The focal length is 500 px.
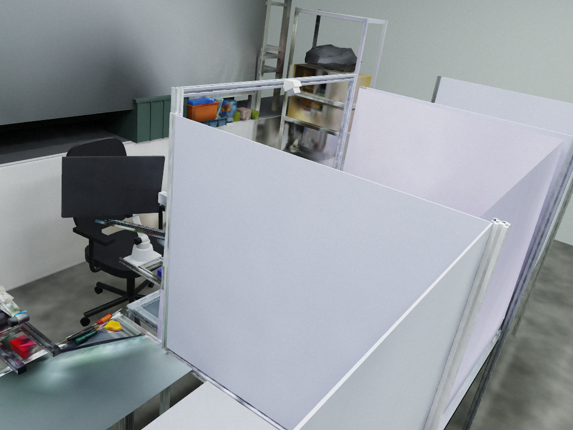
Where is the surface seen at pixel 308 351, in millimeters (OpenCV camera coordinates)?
(68, 414, 1503)

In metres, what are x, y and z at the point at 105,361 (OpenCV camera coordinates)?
(-0.682, 0.552, 1.859)

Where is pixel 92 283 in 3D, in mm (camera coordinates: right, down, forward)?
(-1404, 497, 3569)

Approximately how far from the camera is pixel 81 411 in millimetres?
1635

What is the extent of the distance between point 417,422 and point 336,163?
5.556ft

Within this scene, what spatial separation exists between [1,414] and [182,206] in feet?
2.90

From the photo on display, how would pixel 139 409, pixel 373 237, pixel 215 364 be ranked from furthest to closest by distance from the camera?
pixel 139 409, pixel 215 364, pixel 373 237

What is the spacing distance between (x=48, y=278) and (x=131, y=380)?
2.12 metres

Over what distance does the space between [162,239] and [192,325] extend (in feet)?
1.16

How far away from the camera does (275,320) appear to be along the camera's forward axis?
61.08 inches

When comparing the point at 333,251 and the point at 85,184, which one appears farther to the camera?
the point at 85,184

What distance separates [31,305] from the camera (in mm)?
3249

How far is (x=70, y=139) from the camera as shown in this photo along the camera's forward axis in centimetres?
368.0

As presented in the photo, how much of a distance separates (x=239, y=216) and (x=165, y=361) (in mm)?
747

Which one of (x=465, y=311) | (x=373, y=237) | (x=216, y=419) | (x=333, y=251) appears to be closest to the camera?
(x=465, y=311)

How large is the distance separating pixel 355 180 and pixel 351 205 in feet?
0.22

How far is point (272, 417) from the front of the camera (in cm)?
168.2

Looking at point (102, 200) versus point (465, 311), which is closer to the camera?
point (465, 311)

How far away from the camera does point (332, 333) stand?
4.692 feet

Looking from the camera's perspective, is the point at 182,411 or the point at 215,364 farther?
the point at 215,364

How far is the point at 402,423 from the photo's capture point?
1.01 meters

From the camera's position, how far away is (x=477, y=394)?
2566 mm

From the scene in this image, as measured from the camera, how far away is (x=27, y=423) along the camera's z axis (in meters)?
1.57
